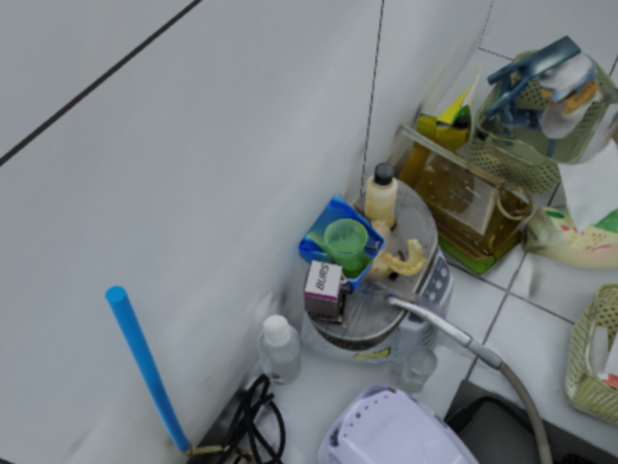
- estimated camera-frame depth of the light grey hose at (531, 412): 515 millimetres
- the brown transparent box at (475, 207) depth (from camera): 592 millimetres
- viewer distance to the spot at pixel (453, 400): 535 millimetres
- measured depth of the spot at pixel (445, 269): 543 millimetres
